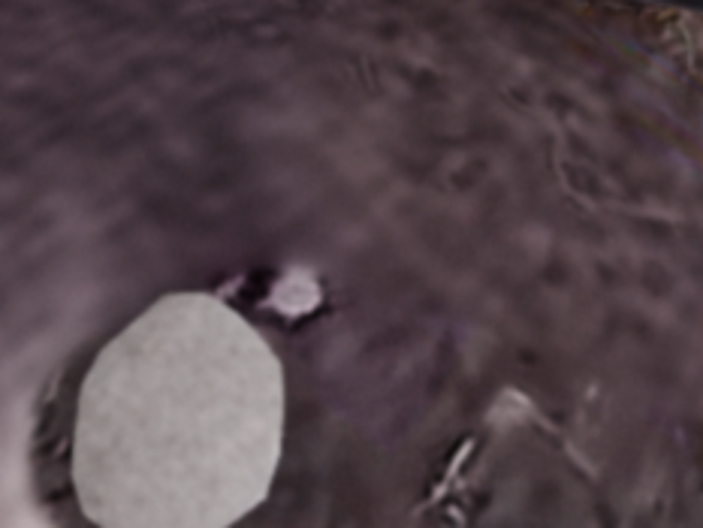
### Need depth of the surface at 233,429 from the camera. Answer in centimeters. Round it. Write numbers in words.
Twenty centimetres

### So is the smooth grey stone at 146,448 further from the camera than 10 centimetres, would you say? Write 1 for yes and 0 for no.
1

### What's the range from the camera to the surface at 191,411 (centimeters)? Round it. Write numbers in words.
Twenty centimetres

### Please estimate how far the surface at 236,333 lies from the surface at 164,442. Answer in centimeters. Round it. Write numbers in words.
Four centimetres

### Kindly provide the distance between the smooth grey stone at 146,448 and the surface at 215,451. Answer in centimeters. Round it. Write numbers in words.
Two centimetres

### Report the depth value at the surface at 236,333. Answer in centimeters. Round it. Write numbers in words.
Twenty-two centimetres

